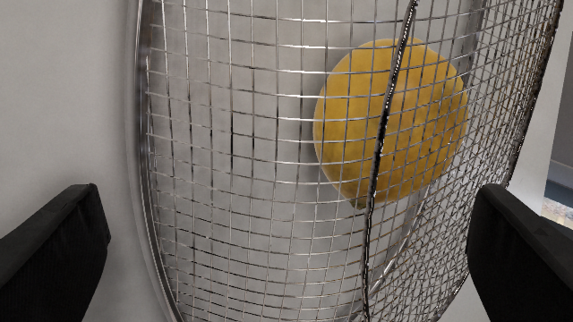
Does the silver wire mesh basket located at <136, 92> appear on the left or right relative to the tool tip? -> Left.
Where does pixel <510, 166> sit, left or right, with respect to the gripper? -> Right.
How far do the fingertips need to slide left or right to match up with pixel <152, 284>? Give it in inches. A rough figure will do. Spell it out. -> Two inches left.
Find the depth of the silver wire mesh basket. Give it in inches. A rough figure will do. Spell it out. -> Six inches.
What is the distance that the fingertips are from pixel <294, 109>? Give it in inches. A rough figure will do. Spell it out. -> Three inches.
